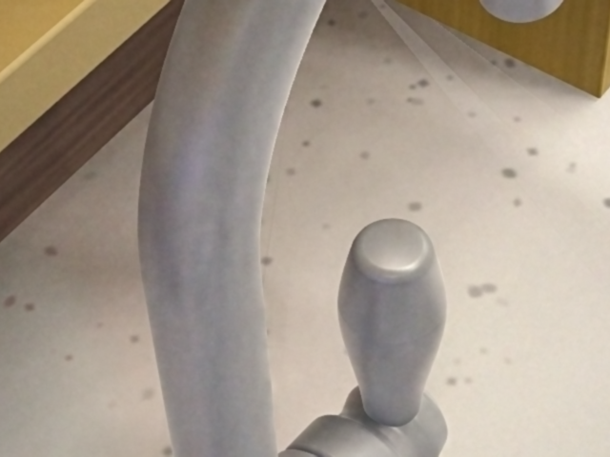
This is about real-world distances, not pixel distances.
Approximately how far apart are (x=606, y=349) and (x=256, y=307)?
0.187m

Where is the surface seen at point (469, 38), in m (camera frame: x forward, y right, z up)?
(0.511, 0.048, 0.056)

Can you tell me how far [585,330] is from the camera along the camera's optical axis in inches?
17.41

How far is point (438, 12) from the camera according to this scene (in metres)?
0.512

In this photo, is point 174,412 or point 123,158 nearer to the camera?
point 174,412

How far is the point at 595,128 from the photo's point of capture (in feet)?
1.595

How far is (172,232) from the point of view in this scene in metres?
0.254

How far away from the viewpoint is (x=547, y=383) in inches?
17.02

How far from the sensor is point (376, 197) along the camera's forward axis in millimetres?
473

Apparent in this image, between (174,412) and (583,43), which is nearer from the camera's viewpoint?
(174,412)

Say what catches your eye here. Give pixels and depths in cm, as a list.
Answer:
- tap lever (410, 332): 33.7 cm
- tap spout (181, 205): 25.1 cm

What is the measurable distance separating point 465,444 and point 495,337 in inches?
1.30

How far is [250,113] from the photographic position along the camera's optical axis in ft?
0.804

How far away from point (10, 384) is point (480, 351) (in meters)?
0.119

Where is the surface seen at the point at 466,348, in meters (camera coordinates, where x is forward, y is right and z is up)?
(0.440, 0.041, -0.031)

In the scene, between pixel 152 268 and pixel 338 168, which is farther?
pixel 338 168

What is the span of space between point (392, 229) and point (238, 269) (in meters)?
0.079

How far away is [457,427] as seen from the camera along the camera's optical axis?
0.425 m
